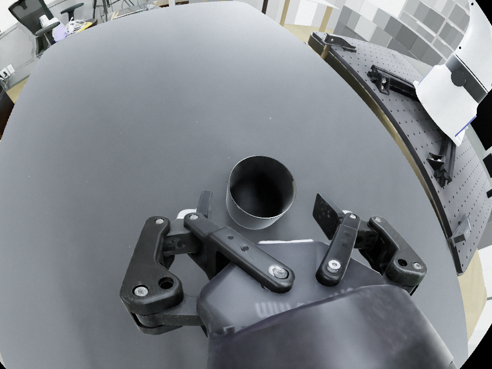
How far is pixel (192, 130) from the fingertips, broken down into sideways, up-down and forward-back? -> left 71 mm; up 43 mm; forward 92 mm
how far left or right do the fingers have to go to be in line with pixel (432, 116) -> right 388 mm
quick check: pixel (176, 30) left or right of the tool tip -> left
Tell me the along-axis distance from the gripper's tips to pixel (176, 30). -> 321 mm
Tell me whether pixel (176, 30) is above or below the gripper axis in the wrist view, and how far. -> up 254 mm
Along the gripper's pointing direction, how far is the fingertip plane from pixel (432, 116)? -> 125 mm
